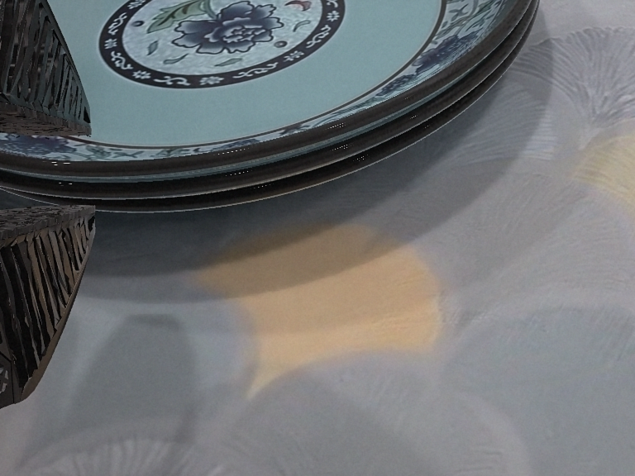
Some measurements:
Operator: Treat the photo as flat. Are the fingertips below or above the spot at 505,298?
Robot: above
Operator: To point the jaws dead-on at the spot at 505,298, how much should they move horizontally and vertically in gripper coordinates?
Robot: right by 8.4 cm; down by 2.9 cm
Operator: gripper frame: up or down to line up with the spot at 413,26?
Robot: up
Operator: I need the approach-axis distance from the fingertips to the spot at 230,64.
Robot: approx. 7.3 cm
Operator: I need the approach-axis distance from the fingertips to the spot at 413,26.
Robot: approx. 8.6 cm
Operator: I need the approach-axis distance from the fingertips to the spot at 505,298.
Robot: approx. 3.6 cm
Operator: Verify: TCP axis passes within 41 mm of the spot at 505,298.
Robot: no
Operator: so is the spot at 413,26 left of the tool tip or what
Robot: no
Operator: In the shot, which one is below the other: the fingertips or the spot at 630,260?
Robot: the spot at 630,260
